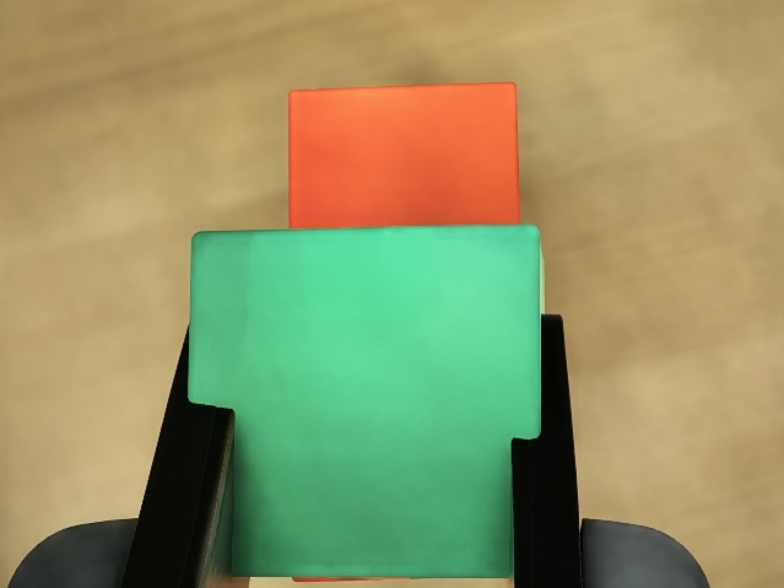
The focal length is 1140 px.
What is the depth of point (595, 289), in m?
0.231
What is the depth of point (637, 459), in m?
0.226
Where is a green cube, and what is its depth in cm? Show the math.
Position in the image: (298, 325)
Edges: (188, 400), (541, 400)
Size in the image = 541 - 188 = 353 px
Physical size ≈ 3.6 cm
Depth = focal length × physical size / size in the image = 1140 × 3.6 / 353 = 11.6 cm
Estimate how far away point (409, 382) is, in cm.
11.6
